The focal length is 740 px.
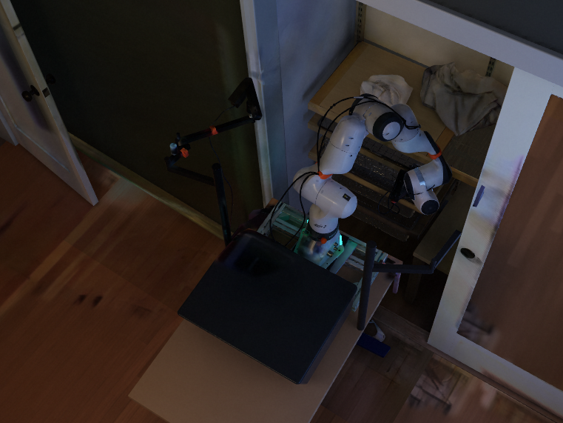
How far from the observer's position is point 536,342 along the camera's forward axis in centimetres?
300.0

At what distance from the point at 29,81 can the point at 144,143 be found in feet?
2.114

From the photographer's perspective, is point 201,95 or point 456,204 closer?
point 201,95

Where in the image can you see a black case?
(236, 292)

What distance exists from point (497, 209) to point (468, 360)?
1245 mm

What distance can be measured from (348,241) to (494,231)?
0.597 meters

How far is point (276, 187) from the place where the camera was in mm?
3278

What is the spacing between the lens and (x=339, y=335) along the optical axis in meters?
2.766

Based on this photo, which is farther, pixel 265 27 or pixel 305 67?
pixel 305 67

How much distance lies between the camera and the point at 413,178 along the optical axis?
277.9 cm

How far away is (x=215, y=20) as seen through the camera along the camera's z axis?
256.6 cm

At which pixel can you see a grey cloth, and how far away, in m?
(482, 96), 3.005 m

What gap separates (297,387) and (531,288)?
0.937m

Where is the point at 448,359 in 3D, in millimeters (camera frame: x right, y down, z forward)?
(811, 718, 3570)

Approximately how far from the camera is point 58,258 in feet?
13.021

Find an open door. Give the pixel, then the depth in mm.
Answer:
(34, 112), 3711 mm

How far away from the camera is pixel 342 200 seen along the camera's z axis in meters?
2.572

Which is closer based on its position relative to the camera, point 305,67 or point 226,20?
point 226,20

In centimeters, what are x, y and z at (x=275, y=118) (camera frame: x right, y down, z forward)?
(-2.4, -36.7, 292.3)

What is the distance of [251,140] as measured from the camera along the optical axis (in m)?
3.040
